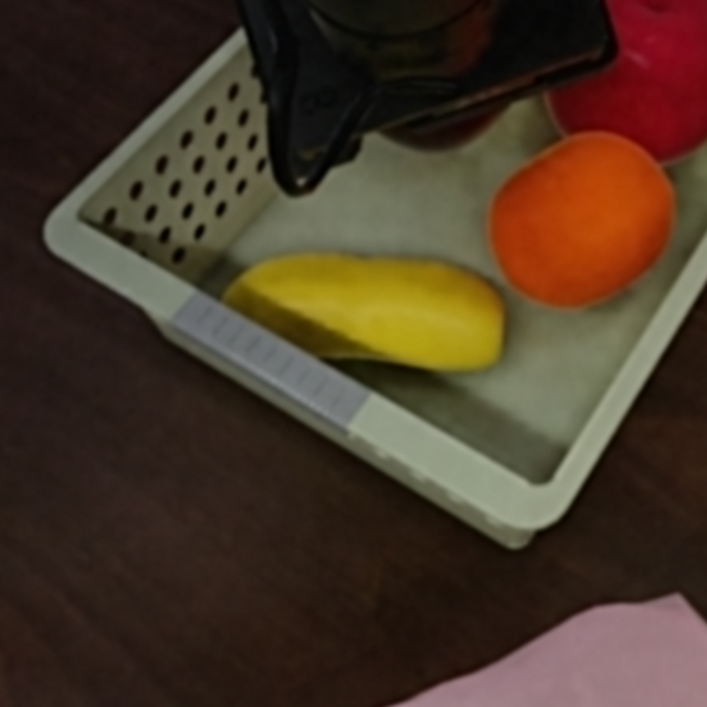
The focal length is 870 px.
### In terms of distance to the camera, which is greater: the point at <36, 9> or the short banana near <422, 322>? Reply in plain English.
The point at <36, 9> is further.

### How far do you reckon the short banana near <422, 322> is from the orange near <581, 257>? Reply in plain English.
It's about 0.064 metres.

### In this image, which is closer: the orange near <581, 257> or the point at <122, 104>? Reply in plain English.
The orange near <581, 257> is closest.

